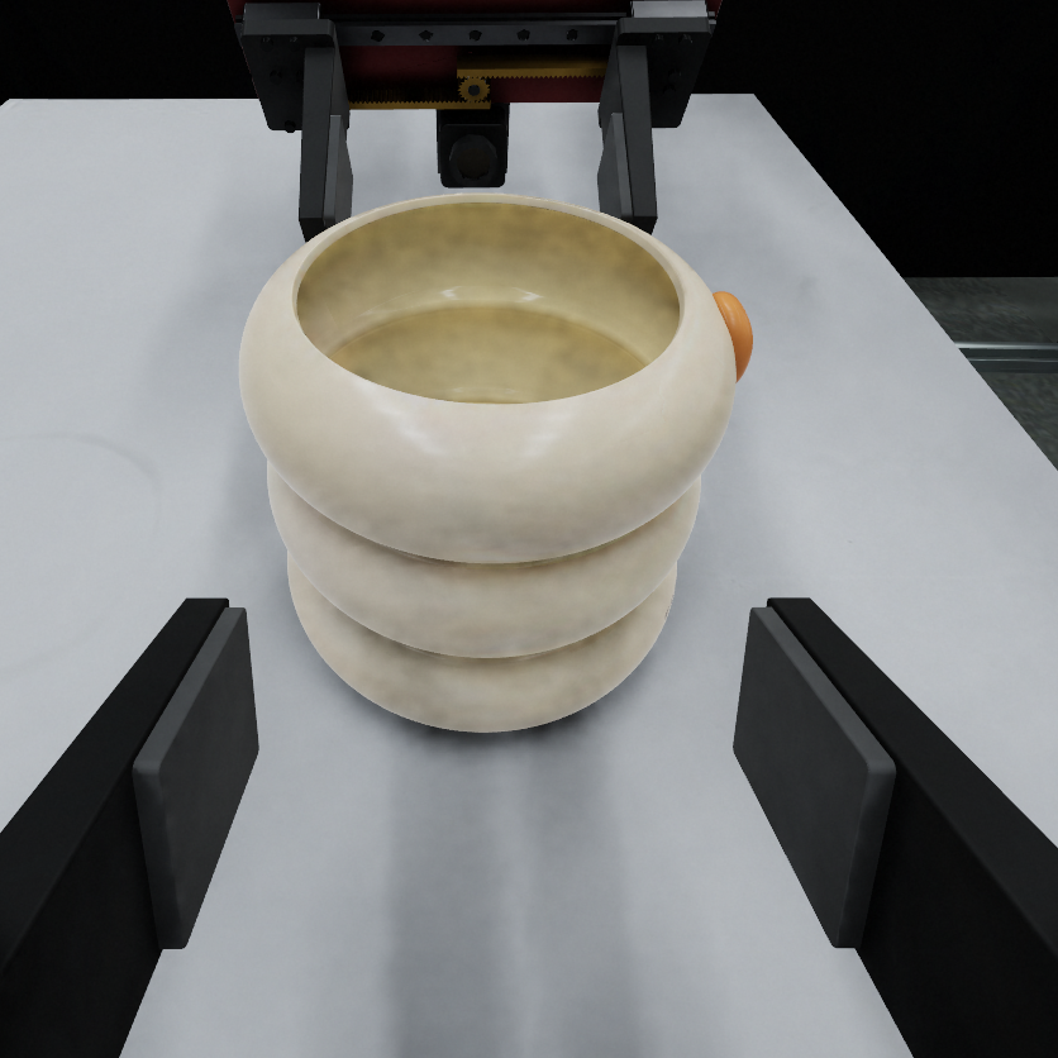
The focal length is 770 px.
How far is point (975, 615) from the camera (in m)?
0.212
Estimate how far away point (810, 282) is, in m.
0.336
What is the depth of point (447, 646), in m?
0.154
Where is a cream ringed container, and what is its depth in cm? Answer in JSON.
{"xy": [380, 370], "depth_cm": 21.9}
